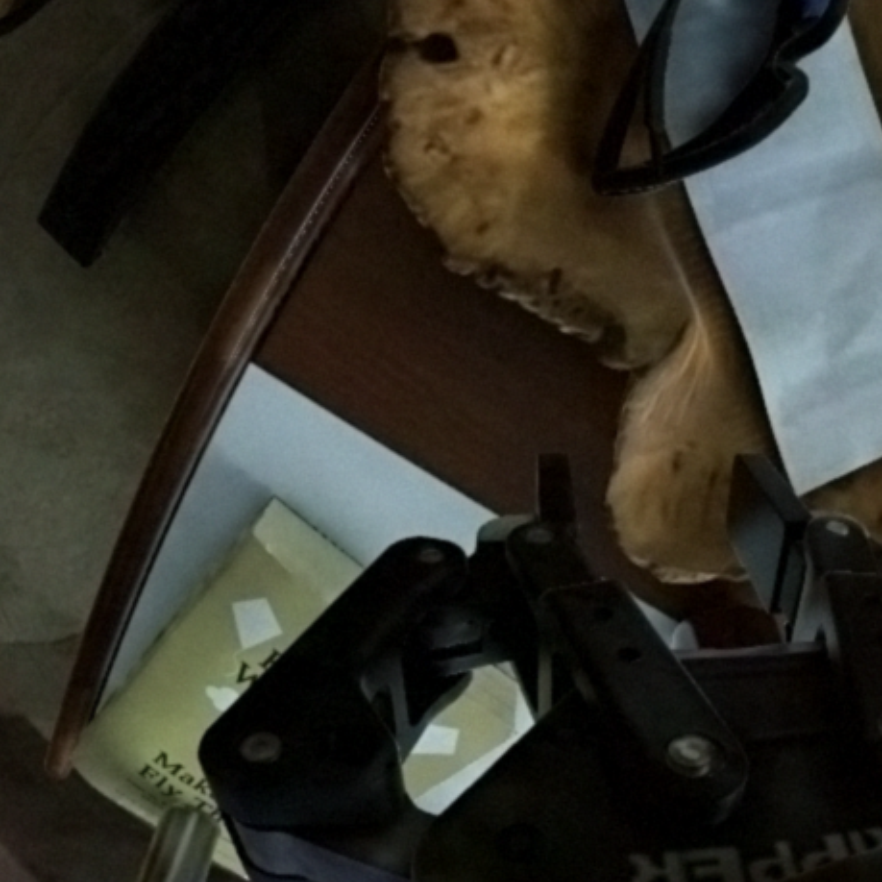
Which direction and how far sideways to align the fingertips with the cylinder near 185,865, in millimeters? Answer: 194 millimeters to the left
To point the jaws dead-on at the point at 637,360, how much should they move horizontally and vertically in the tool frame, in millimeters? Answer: 4 millimeters to the right; 18 millimeters up
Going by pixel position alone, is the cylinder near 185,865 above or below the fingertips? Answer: Below
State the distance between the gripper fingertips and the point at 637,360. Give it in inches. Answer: About 2.1 inches
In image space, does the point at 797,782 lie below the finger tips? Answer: Yes
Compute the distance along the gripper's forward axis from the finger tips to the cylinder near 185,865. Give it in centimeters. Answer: About 3.3 centimeters
